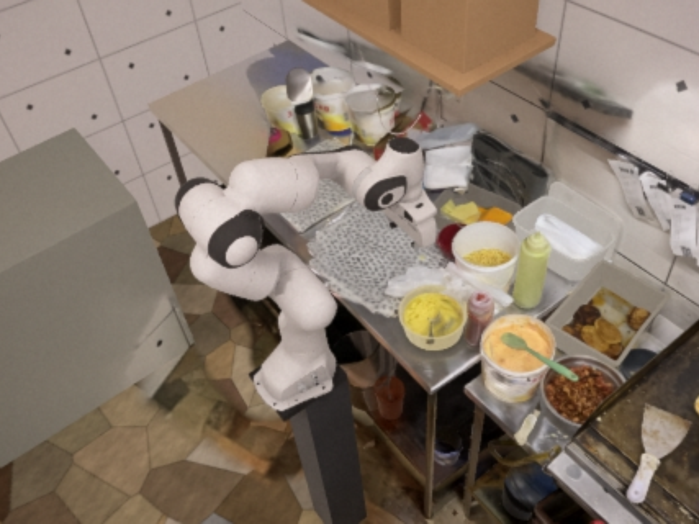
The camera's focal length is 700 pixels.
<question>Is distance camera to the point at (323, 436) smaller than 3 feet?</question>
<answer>nope</answer>
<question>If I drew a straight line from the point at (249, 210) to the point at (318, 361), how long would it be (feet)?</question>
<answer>1.9 feet</answer>
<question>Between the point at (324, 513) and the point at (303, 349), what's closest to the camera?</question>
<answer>the point at (303, 349)</answer>
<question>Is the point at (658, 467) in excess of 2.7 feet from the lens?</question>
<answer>yep</answer>
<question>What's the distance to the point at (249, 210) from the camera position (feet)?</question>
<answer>4.2 feet</answer>
